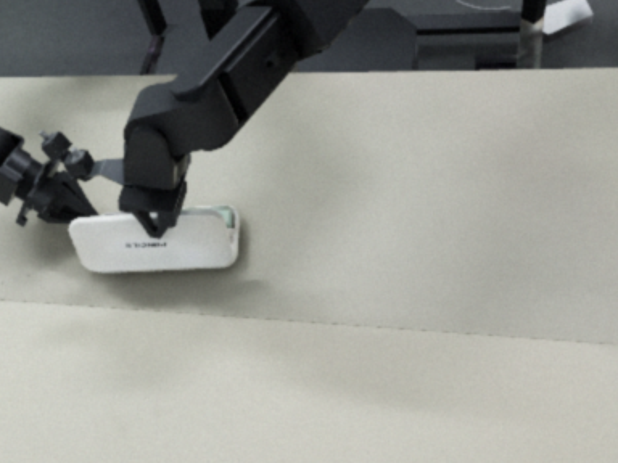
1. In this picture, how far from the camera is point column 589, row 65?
around 216.9 centimeters
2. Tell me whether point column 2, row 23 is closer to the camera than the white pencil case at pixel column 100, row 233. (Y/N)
N
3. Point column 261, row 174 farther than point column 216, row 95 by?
around 30.6 centimeters
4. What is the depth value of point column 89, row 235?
around 104.4 centimeters
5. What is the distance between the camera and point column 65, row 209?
around 112.9 centimeters
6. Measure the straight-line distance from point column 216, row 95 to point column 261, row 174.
around 31.3 centimeters
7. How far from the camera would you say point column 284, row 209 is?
around 112.9 centimeters
